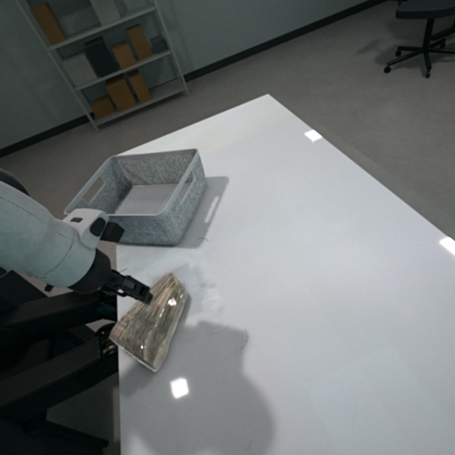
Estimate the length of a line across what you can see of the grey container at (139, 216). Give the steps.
Actual size ≈ 41.0 cm
Edges: (67, 206), (202, 194)
Apparent size = sqrt((202 - 67)^2 + (206 - 194)^2) = 136 px
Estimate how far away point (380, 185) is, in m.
0.793
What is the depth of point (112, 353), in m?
0.907
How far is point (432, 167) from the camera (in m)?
1.816
